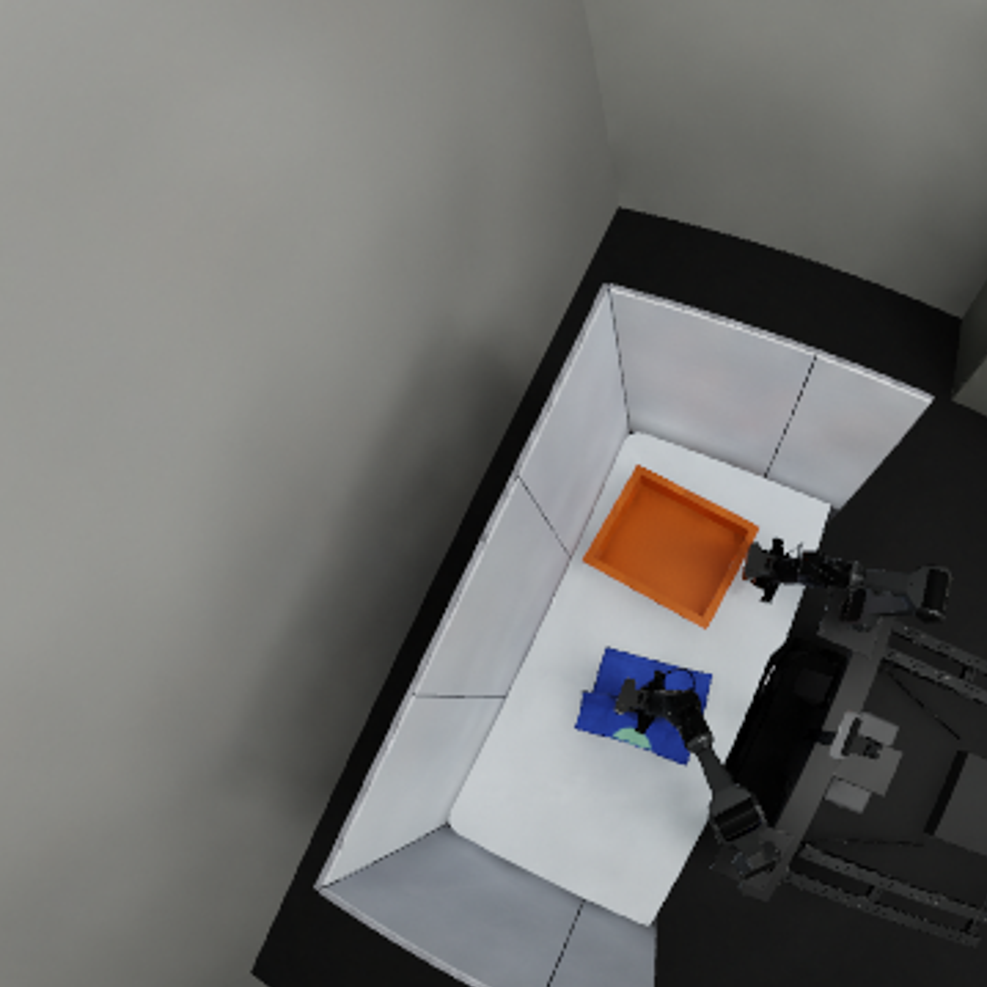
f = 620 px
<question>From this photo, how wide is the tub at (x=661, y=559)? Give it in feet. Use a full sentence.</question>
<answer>Side to side, the width of the tub at (x=661, y=559) is about 1.2 feet.</answer>
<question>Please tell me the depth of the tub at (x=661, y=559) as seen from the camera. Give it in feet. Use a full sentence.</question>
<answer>The distance between the lens and the tub at (x=661, y=559) is 5.1 feet.</answer>
